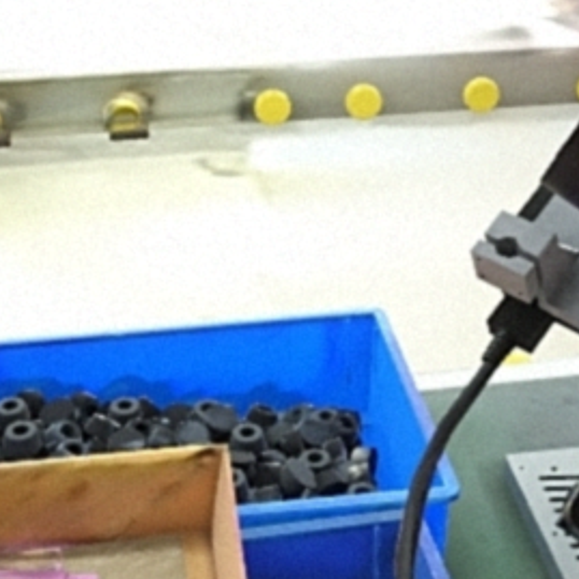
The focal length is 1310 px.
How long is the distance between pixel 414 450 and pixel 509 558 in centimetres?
8.8

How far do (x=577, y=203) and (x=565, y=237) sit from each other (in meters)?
0.084

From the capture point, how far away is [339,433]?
82.6 centimetres

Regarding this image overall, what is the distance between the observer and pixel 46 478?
2.159 feet

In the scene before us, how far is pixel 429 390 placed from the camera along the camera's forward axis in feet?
3.068

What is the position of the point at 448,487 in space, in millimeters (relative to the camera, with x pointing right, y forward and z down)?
(86, 715, 107)

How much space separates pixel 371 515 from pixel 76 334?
0.813 feet

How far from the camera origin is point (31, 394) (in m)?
0.839

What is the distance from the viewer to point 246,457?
78.3 cm

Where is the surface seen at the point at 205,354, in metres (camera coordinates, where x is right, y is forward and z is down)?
(-0.055, 0.861, 0.042)

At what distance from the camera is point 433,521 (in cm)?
72.8

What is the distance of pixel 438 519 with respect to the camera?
2.386ft

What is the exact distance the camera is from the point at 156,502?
0.673m

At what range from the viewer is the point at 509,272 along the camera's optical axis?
38.3 cm

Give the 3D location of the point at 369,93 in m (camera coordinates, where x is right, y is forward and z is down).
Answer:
(0.090, 1.466, -0.221)
